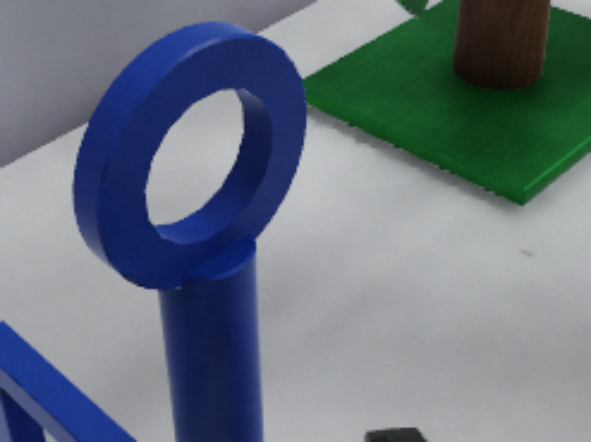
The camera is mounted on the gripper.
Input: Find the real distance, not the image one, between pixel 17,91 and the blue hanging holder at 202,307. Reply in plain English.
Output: I'd say 30.9 centimeters.
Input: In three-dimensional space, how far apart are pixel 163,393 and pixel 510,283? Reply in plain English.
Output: Somewhere around 11.5 centimeters.
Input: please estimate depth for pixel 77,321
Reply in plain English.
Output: Roughly 31.5 centimeters from the viewpoint.
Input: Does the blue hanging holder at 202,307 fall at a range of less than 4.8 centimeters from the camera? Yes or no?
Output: No.
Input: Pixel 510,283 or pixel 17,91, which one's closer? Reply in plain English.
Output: The nearer one is pixel 510,283.
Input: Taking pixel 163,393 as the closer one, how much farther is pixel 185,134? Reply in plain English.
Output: 10.5 centimeters, approximately.
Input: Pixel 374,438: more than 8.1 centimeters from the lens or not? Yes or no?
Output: Yes.
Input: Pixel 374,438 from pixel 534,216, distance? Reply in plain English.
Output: About 25.3 centimeters, straight-line.
